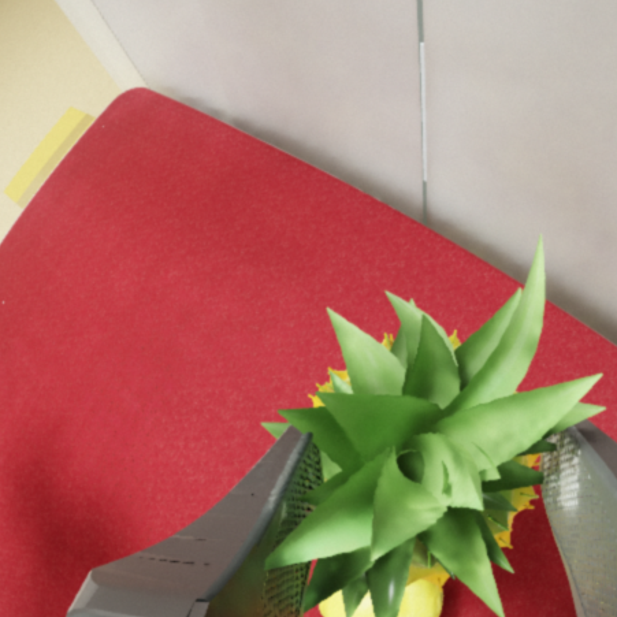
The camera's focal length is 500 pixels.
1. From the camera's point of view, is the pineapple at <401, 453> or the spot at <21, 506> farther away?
The spot at <21, 506>
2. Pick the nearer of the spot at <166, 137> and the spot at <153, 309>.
The spot at <153, 309>
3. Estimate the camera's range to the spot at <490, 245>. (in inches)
About 16.1 inches
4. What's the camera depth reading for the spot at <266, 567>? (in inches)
About 2.9 inches
